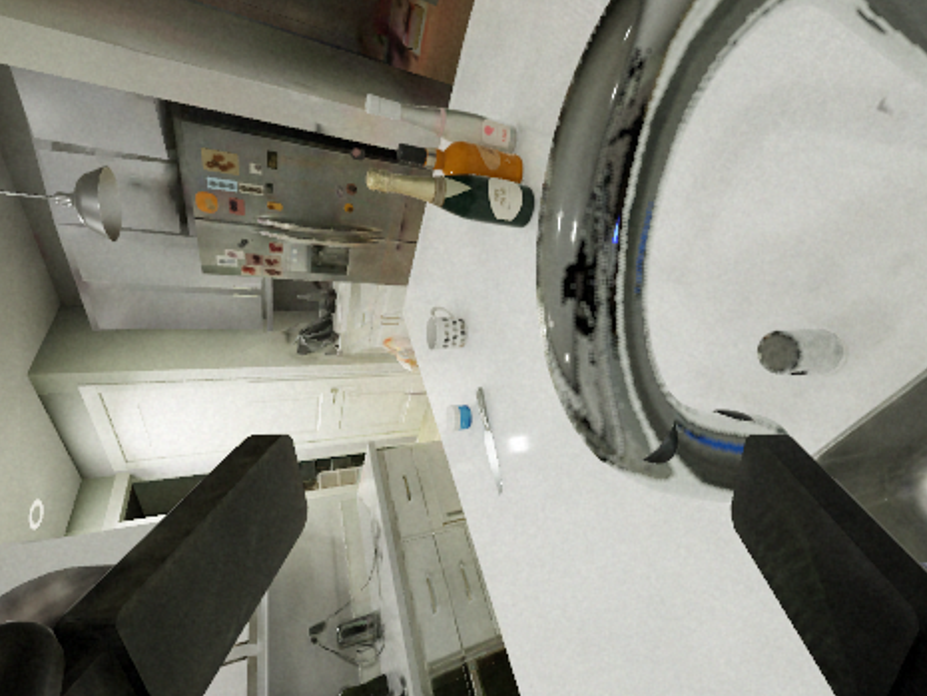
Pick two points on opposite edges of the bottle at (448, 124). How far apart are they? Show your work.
Real size ≈ 30.2 cm
Edge pixels: (366, 110), (516, 137)
Apparent size = √((516 - 366)² + (137 - 110)²) = 152 px
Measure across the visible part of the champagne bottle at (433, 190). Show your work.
Real size ≈ 31.6 cm
Edge pixels: (367, 180), (534, 207)
Apparent size = √((534 - 367)² + (207 - 180)²) = 169 px
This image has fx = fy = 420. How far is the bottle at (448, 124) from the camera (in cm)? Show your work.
Distance = focal length · real size / apparent size = 420 · 30.2 / 152 = 83.4 cm
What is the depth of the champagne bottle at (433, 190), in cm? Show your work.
Distance = focal length · real size / apparent size = 420 · 31.6 / 169 = 78.5 cm
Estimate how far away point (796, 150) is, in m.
0.432
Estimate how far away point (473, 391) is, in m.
1.143
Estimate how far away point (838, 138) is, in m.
0.400
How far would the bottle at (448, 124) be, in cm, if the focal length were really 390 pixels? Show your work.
Distance = focal length · real size / apparent size = 390 · 30.2 / 152 = 77.5 cm
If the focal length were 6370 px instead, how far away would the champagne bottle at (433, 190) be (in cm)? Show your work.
Distance = focal length · real size / apparent size = 6370 · 31.6 / 169 = 1191.1 cm
